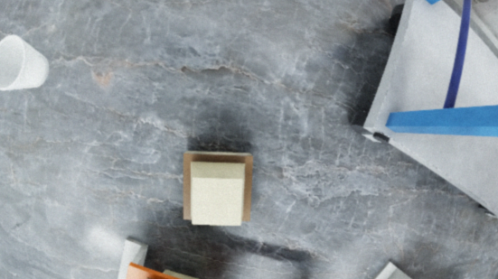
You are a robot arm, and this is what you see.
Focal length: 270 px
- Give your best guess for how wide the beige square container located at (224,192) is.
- 4.9 centimeters
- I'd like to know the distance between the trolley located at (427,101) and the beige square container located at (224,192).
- 15.4 centimeters
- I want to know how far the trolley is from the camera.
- 15.9 centimeters
